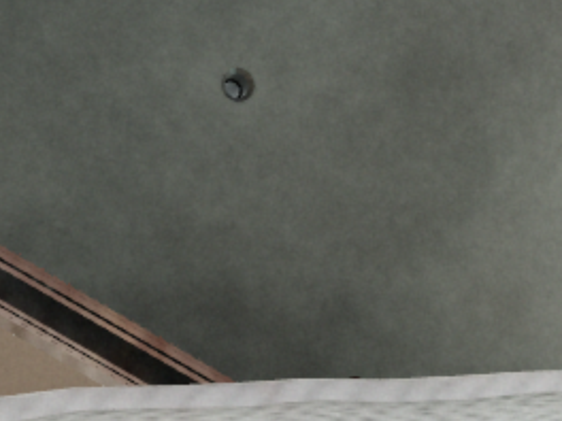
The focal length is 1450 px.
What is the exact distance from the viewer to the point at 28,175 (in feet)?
1.685

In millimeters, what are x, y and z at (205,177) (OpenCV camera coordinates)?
(-28, -12, 533)

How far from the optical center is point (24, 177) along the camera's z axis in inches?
20.20

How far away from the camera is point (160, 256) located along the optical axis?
0.524 meters

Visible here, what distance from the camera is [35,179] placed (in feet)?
1.687

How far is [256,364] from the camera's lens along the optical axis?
529 millimetres

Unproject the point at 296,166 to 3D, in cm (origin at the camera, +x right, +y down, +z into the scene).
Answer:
(0.6, -1.6, 54.4)

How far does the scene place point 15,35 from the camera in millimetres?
519

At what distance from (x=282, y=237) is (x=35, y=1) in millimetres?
124

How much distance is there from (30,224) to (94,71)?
61 millimetres

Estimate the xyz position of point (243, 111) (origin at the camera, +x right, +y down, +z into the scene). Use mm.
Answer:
(-14, -36, 541)

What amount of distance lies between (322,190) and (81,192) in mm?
91

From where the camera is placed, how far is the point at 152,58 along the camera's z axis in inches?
21.00

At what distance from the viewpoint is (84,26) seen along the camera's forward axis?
1.730 ft

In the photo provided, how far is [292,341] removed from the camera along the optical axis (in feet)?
1.753
